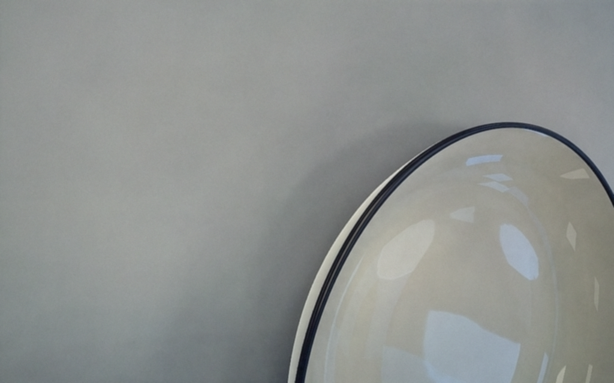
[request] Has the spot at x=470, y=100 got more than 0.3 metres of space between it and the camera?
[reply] nope
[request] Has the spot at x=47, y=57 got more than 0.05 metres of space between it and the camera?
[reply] yep
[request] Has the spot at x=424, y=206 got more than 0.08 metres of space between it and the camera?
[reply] yep
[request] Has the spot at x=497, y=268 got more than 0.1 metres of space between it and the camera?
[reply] yep
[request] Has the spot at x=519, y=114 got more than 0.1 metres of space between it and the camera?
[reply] yep
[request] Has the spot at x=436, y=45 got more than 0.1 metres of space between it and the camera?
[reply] yep
